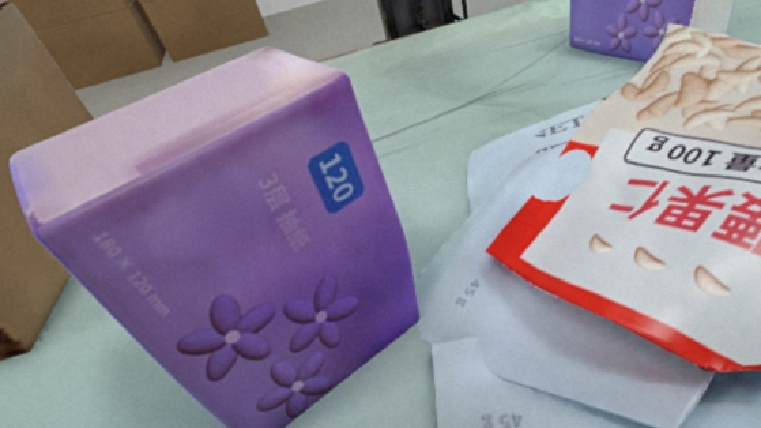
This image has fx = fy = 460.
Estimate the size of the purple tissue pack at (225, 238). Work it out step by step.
True span ≈ 14.0 cm
Endpoints: (162, 89), (300, 414)
Apparent span = sqrt((300 - 162)^2 + (414 - 89)^2) = 353 px
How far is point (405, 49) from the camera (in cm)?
54.4
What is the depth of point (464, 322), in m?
0.225
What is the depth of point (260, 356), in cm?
17.9
